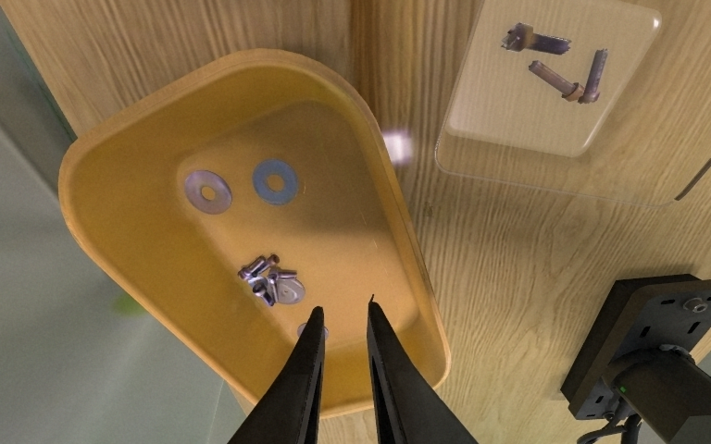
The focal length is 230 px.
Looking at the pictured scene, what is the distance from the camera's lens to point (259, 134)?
0.487 feet

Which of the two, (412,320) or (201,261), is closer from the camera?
(201,261)

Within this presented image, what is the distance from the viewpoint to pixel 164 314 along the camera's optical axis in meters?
0.141

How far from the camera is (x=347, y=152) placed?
6.05 inches

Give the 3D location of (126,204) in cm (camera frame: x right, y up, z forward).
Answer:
(-13.3, 1.0, 13.4)

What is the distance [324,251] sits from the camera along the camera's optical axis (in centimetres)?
19.0

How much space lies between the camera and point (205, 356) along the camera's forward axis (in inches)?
6.19

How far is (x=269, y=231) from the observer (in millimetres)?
181

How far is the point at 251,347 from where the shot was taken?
0.194m

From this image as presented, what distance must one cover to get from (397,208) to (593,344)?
0.292 meters

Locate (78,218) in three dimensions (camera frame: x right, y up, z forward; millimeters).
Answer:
(-136, 2, 113)

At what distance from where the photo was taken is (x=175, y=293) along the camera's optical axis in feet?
0.491

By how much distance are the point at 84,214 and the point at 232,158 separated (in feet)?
0.252

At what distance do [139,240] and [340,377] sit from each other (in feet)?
0.638

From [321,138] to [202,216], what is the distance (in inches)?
4.33

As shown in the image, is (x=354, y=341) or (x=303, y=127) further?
(x=354, y=341)

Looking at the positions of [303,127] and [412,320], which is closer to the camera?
[303,127]
